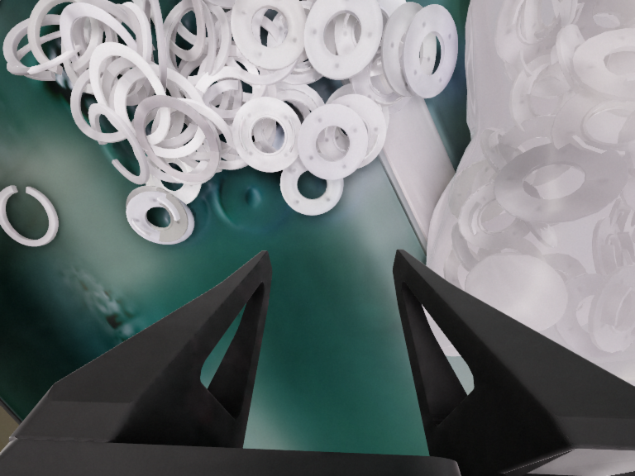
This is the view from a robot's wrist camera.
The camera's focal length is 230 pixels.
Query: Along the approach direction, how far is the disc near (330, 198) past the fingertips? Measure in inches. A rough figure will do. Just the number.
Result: 3
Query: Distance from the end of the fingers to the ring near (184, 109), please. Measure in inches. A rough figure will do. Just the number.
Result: 5
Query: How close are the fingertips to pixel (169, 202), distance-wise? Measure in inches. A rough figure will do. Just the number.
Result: 5
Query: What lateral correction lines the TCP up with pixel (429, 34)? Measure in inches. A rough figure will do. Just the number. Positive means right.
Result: 2
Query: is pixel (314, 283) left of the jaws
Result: yes
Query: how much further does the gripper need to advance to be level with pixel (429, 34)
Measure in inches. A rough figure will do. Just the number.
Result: 4
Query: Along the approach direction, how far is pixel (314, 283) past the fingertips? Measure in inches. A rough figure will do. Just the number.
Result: 2
